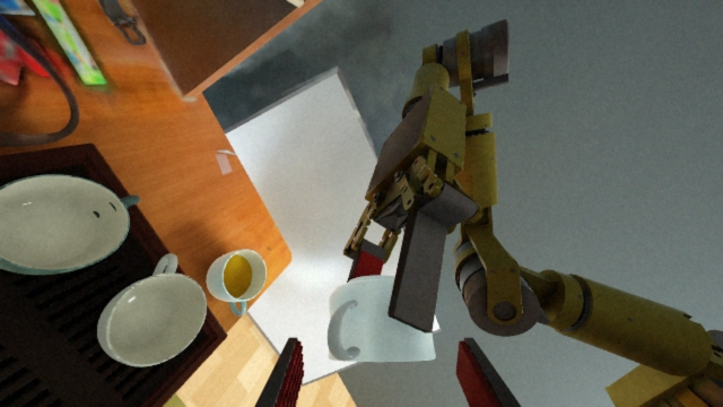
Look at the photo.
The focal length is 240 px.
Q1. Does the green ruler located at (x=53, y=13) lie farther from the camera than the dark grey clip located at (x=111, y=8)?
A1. No

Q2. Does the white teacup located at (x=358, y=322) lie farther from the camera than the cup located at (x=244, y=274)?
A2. No

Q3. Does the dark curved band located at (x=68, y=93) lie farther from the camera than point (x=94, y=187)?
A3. Yes

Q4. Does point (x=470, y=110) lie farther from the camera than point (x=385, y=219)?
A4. Yes

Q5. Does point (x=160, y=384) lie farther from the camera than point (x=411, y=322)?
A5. Yes

